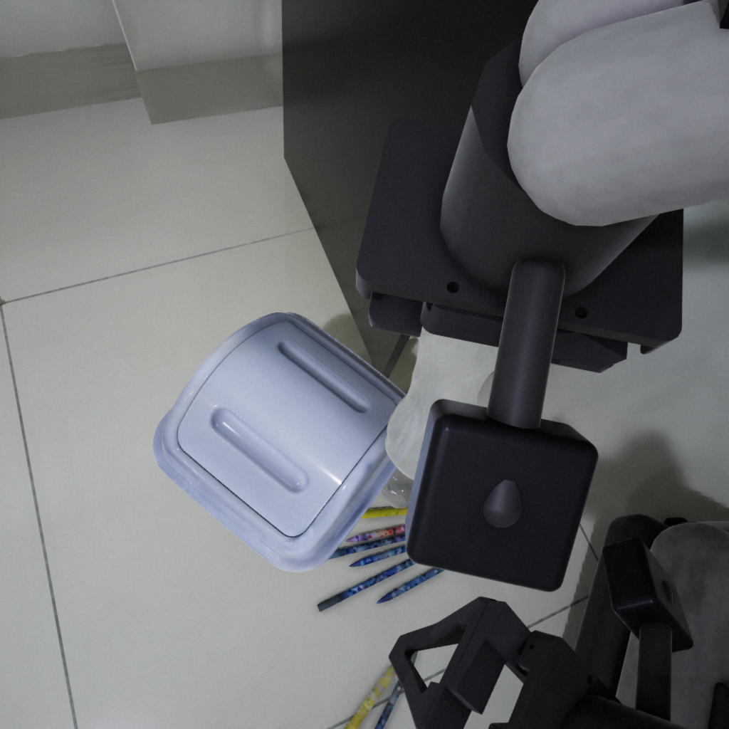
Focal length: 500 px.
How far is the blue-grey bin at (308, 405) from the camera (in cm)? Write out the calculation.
Physical span ≈ 17.1 cm
Opposite edges: (197, 368), (371, 503)
Span in pixels = √((371 − 197)² + (503 − 368)²) = 220 px
Distance = focal length × physical span ÷ span in pixels = 500 × 17.1 ÷ 220 = 38.9 cm
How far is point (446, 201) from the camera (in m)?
0.15
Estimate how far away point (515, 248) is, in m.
0.13
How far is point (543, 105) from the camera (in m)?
0.10
